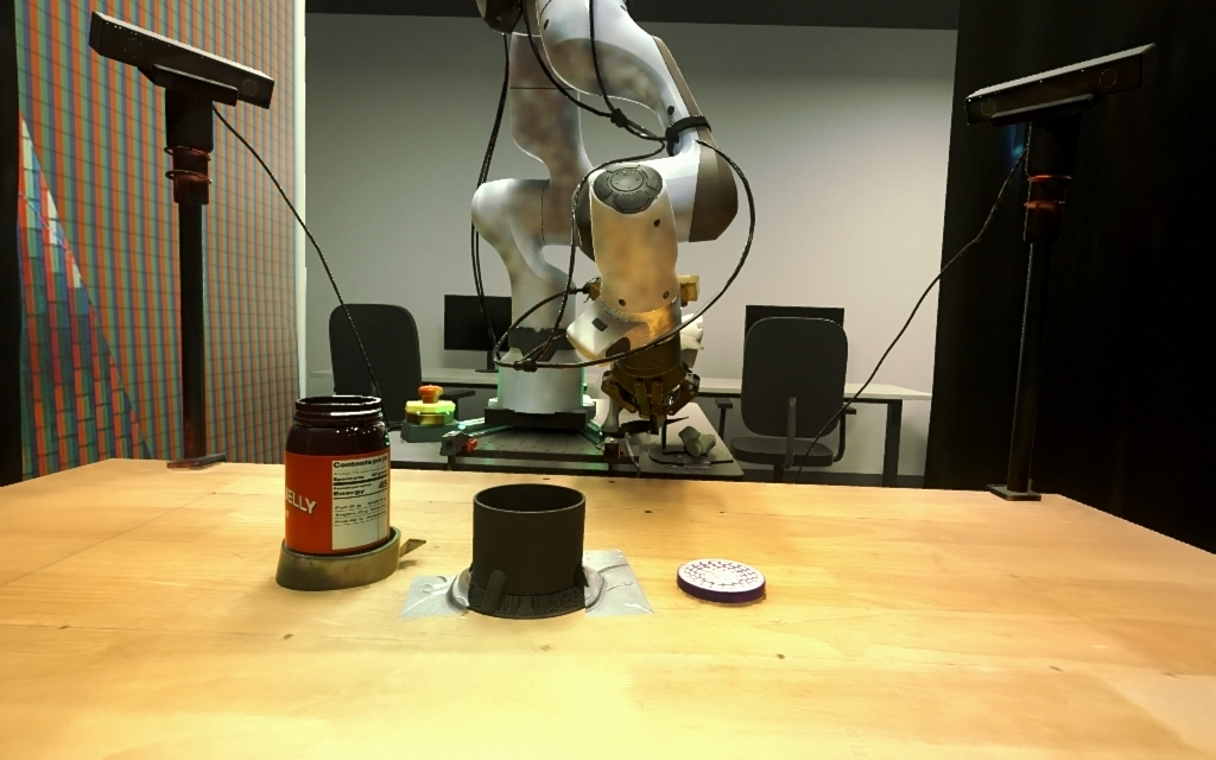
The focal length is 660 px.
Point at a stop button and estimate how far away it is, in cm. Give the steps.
Position in the image: (436, 418)
Edges: (429, 386), (429, 442)
Size in the image = 442 - 386 = 56 px
True size ≈ 9.6 cm
Distance from the camera = focal length * true size / size in the image = 660 * 9.6 / 56 = 113.1 cm
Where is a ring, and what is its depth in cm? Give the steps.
Position in the image: (334, 572)
Edges: (276, 568), (410, 551)
Size in the image = sqrt((410 - 276)^2 + (568 - 551)^2) = 135 px
True size ≈ 9.5 cm
Distance from the camera = focal length * true size / size in the image = 660 * 9.5 / 135 = 46.4 cm
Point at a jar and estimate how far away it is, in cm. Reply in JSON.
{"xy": [325, 439], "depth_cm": 45.3}
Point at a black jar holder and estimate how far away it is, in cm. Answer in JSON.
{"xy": [549, 520], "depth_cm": 43.5}
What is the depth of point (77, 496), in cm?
66.4
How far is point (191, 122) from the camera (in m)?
0.772
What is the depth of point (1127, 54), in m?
0.687
